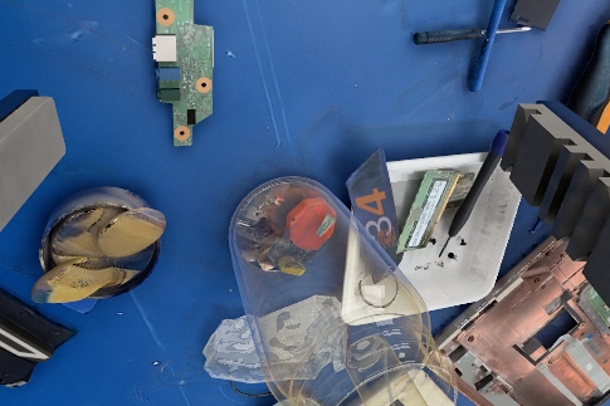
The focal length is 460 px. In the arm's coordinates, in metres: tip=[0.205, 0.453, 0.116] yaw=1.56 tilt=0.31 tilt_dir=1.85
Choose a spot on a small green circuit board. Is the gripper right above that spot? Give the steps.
Small green circuit board: at (174, 5)
Spot straight below the gripper: (185, 4)
Gap right in the picture ~ -0.005 m
Gap up in the picture ~ 0.000 m
Picture right, in the arm's axes = (cos(yaw), sin(yaw)) = (cos(1.56), sin(1.56)) = (0.011, 1.000)
Picture up, in the arm's axes = (-sin(yaw), cos(yaw)) = (-1.000, 0.011)
Move = gap right * picture right + gap up * picture up = -0.005 * (0.011, 1.000) + 0.000 * (-1.000, 0.011) = (0.000, -0.005) m
New position = tip + move = (0.205, 0.453) + (0.000, -0.005) = (0.205, 0.448) m
Length of the move = sqrt(0.000**2 + (-0.005)**2) = 0.005 m
Lined up (within 0.02 m)? 0.005 < 0.02, so yes
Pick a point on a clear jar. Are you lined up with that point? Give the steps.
Clear jar: at (302, 290)
Spot straight below the gripper: (185, 4)
Gap right in the picture ~ 0.031 m
Gap up in the picture ~ -0.103 m
Picture right, in the arm's axes = (cos(yaw), sin(yaw)) = (cos(1.56), sin(1.56)) = (0.011, 1.000)
Picture up, in the arm's axes = (-sin(yaw), cos(yaw)) = (-1.000, 0.011)
Move = gap right * picture right + gap up * picture up = 0.031 * (0.011, 1.000) + (-0.103) * (-1.000, 0.011) = (0.103, 0.030) m
New position = tip + move = (0.205, 0.453) + (0.103, 0.030) = (0.308, 0.483) m
Length of the move = sqrt(0.103**2 + 0.030**2) = 0.107 m
Lined up (within 0.02 m)? 0.107 >= 0.02, so no
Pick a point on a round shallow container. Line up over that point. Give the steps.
Round shallow container: at (92, 260)
Spot straight below the gripper: (185, 4)
Gap right in the picture ~ -0.059 m
Gap up in the picture ~ -0.126 m
Picture right, in the arm's axes = (cos(yaw), sin(yaw)) = (cos(1.56), sin(1.56)) = (0.011, 1.000)
Picture up, in the arm's axes = (-sin(yaw), cos(yaw)) = (-1.000, 0.011)
Move = gap right * picture right + gap up * picture up = -0.059 * (0.011, 1.000) + (-0.126) * (-1.000, 0.011) = (0.125, -0.060) m
New position = tip + move = (0.205, 0.453) + (0.125, -0.060) = (0.330, 0.393) m
Length of the move = sqrt(0.125**2 + (-0.060)**2) = 0.139 m
Lined up before the move (within 0.02 m)? 0.139 >= 0.02, so no
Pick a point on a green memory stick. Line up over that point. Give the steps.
Green memory stick: at (416, 228)
Spot straight below the gripper: (185, 4)
Gap right in the picture ~ 0.148 m
Gap up in the picture ~ -0.150 m
Picture right, in the arm's axes = (cos(yaw), sin(yaw)) = (cos(1.56), sin(1.56)) = (0.011, 1.000)
Picture up, in the arm's axes = (-sin(yaw), cos(yaw)) = (-1.000, 0.011)
Move = gap right * picture right + gap up * picture up = 0.148 * (0.011, 1.000) + (-0.150) * (-1.000, 0.011) = (0.152, 0.146) m
New position = tip + move = (0.205, 0.453) + (0.152, 0.146) = (0.357, 0.599) m
Length of the move = sqrt(0.152**2 + 0.146**2) = 0.211 m
Lined up before the move (within 0.02 m)? 0.211 >= 0.02, so no
